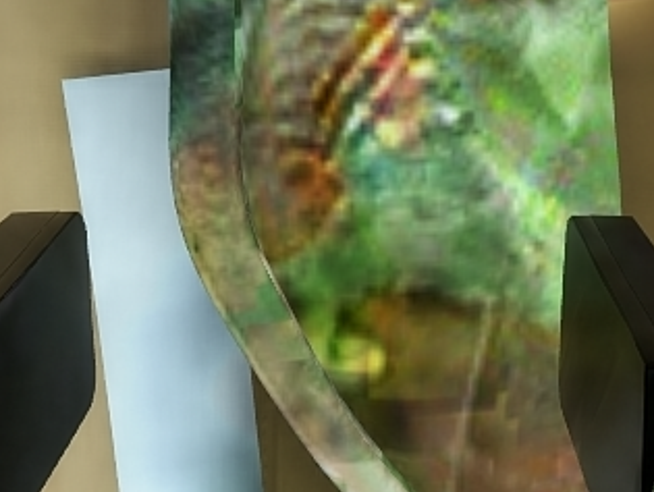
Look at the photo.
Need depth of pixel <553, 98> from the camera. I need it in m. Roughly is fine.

0.14

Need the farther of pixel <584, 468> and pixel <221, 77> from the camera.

pixel <221, 77>

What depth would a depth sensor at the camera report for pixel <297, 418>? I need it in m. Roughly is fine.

0.14

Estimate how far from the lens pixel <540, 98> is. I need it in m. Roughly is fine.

0.14

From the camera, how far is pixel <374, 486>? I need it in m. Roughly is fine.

0.15

